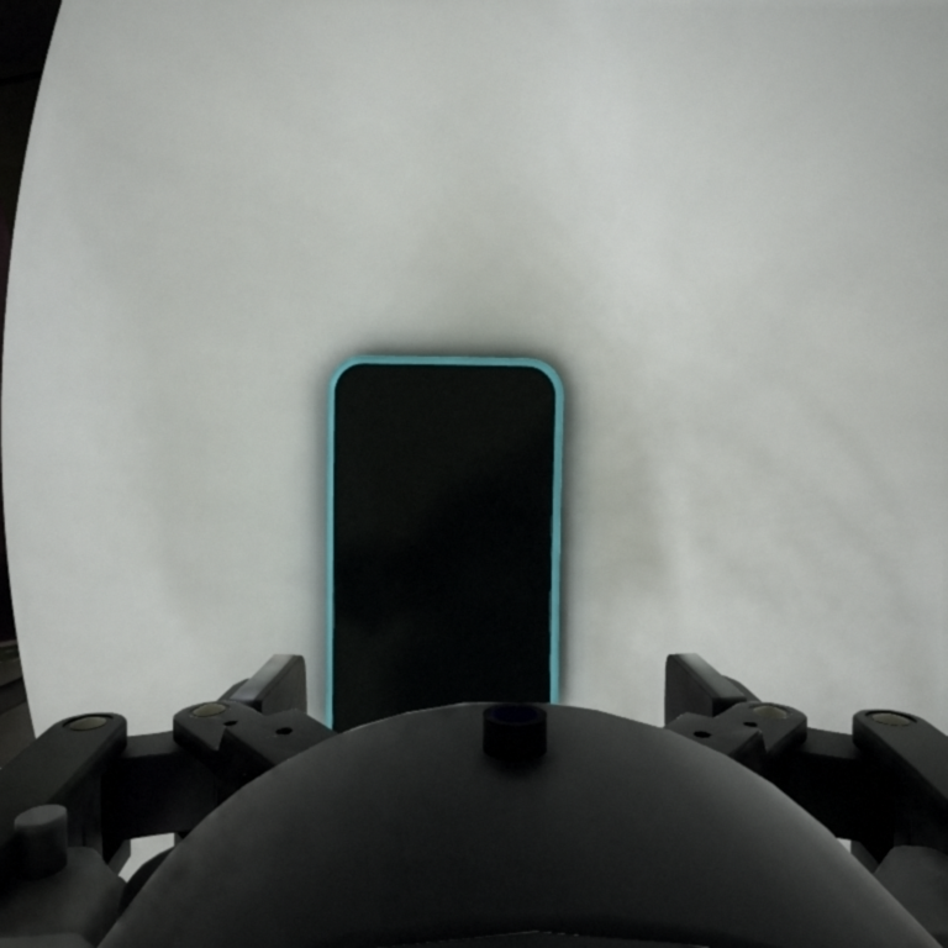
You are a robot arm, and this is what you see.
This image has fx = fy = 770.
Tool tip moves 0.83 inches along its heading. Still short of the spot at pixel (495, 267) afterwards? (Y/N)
Y.
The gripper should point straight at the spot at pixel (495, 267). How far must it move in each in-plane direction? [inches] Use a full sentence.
The gripper is lined up with the spot at pixel (495, 267) once it moves 0.2 inches to the right and 4.5 inches up.
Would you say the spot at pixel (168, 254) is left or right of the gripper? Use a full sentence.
To bring the tool in line with the spot at pixel (168, 254), nudge it left.
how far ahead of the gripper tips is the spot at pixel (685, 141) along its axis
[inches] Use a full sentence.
Measured along the approach axis, the fingertips are short of the spot at pixel (685, 141) by 1.8 inches.
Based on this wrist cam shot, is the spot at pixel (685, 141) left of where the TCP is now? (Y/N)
N.
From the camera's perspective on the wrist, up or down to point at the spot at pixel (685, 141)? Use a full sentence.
In my own camera frame, to point at the spot at pixel (685, 141) I have to go up.
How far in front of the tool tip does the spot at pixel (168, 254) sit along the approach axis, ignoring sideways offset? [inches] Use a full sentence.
Along where the gripper points, the separation between its tips and the spot at pixel (168, 254) is 1.9 inches.
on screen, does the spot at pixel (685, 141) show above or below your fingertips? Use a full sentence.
The spot at pixel (685, 141) appears above the fingertips in the photo.
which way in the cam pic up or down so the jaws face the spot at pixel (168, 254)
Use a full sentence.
In the wrist camera image, pointing straight at the spot at pixel (168, 254) requires the gripper to move up.
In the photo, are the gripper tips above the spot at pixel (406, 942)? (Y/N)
Y.
